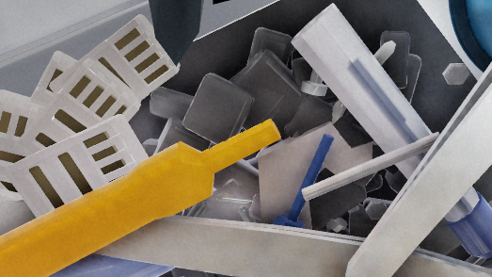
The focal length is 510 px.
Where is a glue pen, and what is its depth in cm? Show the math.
Location: (385, 121)
Opposite edges: (310, 20), (407, 145)
Size in the image = √((407 - 310)² + (145 - 20)²) = 158 px
Actual size ≈ 2.5 cm
Distance = focal length · actual size / size in the image = 510 · 2.5 / 158 = 8.1 cm
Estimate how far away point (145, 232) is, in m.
0.087
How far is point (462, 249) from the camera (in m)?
0.096
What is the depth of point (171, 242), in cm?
8.6
